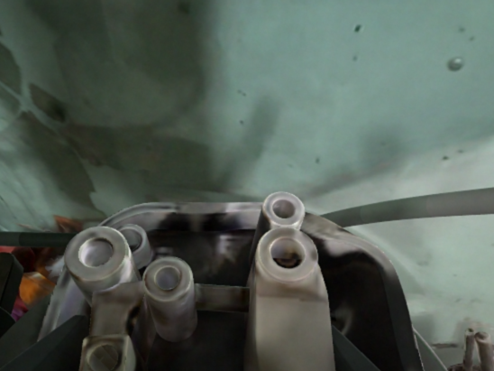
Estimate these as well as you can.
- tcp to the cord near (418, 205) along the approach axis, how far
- 2.3 inches
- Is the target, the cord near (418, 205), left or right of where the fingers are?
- Right
